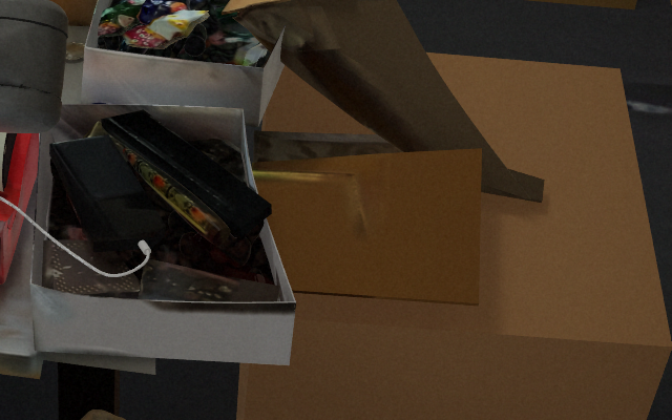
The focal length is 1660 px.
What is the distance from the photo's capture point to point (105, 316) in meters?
1.671

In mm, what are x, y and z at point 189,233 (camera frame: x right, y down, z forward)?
(-154, 25, 1745)

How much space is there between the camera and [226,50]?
203.2 cm

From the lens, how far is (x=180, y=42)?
1980 mm

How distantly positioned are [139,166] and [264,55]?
33.6 cm

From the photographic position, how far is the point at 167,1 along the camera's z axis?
6.591ft

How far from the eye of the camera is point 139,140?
5.958 feet

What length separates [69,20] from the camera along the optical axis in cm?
210.8

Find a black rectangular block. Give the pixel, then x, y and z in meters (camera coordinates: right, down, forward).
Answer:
(110, 181), at (-0.239, -0.031, 1.763)

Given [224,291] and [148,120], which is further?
[148,120]

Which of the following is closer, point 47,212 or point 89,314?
point 89,314

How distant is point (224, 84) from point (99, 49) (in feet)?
0.499

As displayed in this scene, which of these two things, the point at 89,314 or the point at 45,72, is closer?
the point at 45,72

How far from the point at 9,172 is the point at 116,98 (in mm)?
219

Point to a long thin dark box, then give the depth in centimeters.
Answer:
[214,231], 171.1 centimeters

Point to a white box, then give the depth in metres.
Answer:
(167,322), 1.681 metres

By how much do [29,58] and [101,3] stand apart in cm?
64.0

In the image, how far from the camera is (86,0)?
209.1 cm

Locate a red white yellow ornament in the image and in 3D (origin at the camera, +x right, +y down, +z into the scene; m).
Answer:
(172,25), at (-0.193, -0.218, 1.965)

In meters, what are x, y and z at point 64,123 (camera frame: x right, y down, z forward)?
(-0.307, -0.098, 1.873)

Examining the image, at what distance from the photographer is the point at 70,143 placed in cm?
179.8
